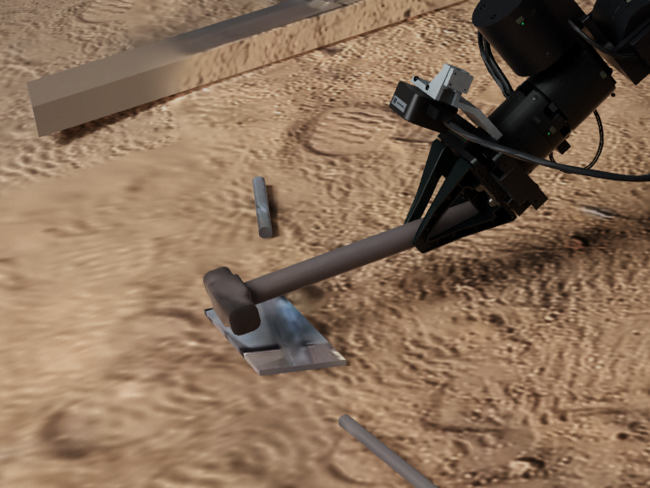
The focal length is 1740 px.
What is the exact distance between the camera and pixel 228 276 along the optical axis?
1.391 meters

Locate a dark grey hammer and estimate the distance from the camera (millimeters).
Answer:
[236,296], 1362 millimeters

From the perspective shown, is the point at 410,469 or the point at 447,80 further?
the point at 447,80

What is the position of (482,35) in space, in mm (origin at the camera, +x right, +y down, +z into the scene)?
(125, -165, 1380)

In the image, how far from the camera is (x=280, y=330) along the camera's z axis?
141.4cm

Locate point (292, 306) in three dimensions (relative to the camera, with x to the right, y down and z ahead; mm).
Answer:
(-27, 52, 1449)

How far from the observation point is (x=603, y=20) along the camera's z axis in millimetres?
1411

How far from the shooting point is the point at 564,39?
137.6 centimetres

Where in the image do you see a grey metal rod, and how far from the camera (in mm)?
(356,429), 1261 mm

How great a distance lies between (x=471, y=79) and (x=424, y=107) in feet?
0.143

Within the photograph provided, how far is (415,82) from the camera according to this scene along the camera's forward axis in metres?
1.389

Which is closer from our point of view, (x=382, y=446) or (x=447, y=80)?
(x=382, y=446)

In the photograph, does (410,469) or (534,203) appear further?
(534,203)

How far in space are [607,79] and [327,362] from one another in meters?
0.319

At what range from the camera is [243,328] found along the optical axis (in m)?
1.353

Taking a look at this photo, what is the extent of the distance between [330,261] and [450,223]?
0.343 feet

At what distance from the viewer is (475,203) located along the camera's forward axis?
4.628 feet

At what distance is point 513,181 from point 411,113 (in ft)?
0.318

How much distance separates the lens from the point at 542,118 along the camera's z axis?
4.558 ft
